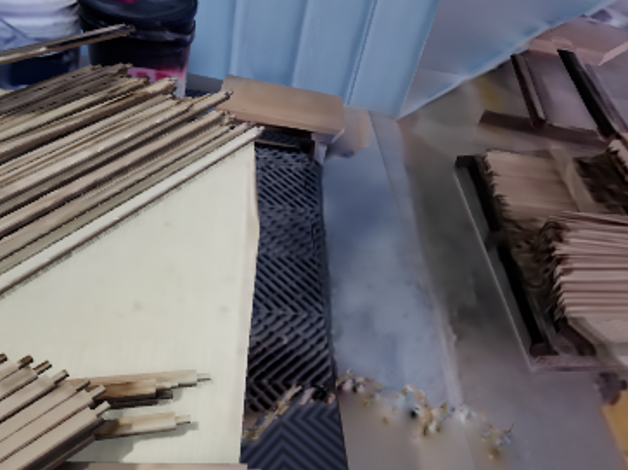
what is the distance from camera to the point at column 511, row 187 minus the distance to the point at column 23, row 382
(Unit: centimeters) About 146 centimetres.
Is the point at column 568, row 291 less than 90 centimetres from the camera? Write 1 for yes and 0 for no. 0
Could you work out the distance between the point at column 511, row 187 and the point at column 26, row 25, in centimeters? It comes to 154 centimetres.
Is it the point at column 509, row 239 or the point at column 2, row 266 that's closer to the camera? The point at column 2, row 266, I think.
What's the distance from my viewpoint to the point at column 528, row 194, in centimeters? 187 centimetres from the camera.
